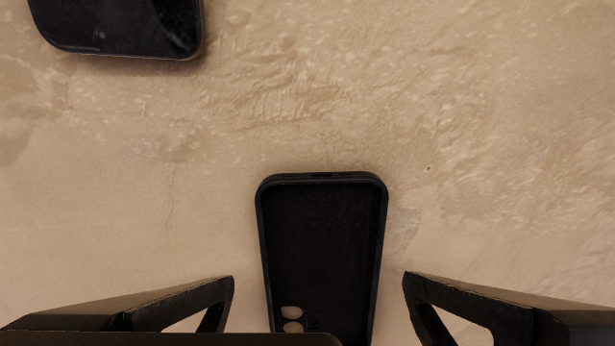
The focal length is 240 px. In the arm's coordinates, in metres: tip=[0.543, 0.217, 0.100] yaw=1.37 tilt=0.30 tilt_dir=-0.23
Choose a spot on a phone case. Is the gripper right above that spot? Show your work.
Phone case: pixel (337, 291)
Spot straight below the gripper: (316, 240)
Offset right in the picture ≈ 0.016 m
Offset up in the picture ≈ -0.045 m
Picture right, in the arm's axes = (cos(yaw), sin(yaw)) = (cos(1.37), sin(1.37)) = (0.199, 0.980)
Picture up, in the arm's axes = (-sin(yaw), cos(yaw)) = (-0.980, 0.199)
Move = offset right × picture right + offset up × picture up = 0.016 × (0.199, 0.980) + (-0.045) × (-0.980, 0.199) = (0.047, 0.007) m
Goal = tip + move = (0.543, 0.217) + (0.047, 0.007) = (0.590, 0.224) m
Length of the move = √(0.047² + 0.007²) = 0.048 m
Lined up (within 0.02 m)? 0.048 ≥ 0.02, so no
